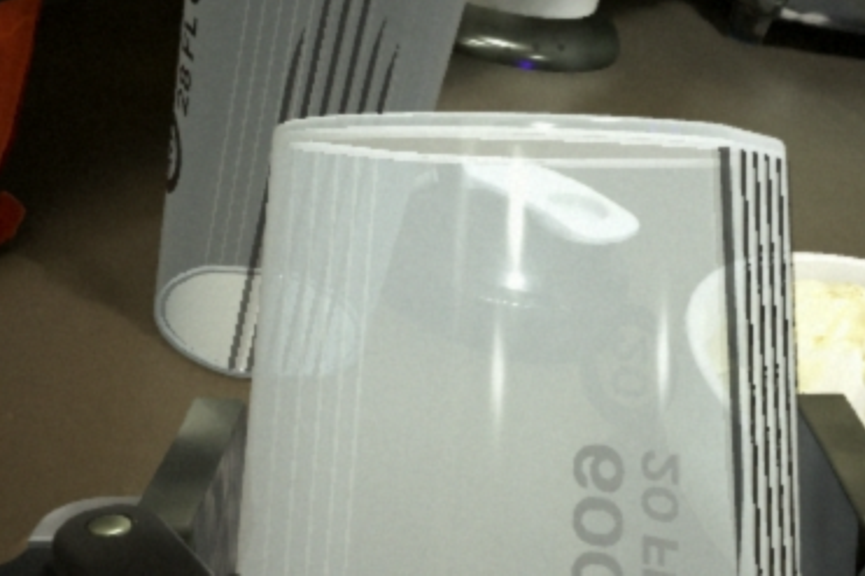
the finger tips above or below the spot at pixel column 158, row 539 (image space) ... Above.
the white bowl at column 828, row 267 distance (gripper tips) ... 26 cm.
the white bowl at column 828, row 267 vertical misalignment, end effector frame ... 5 cm down.
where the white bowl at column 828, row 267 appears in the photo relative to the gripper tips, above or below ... Above.
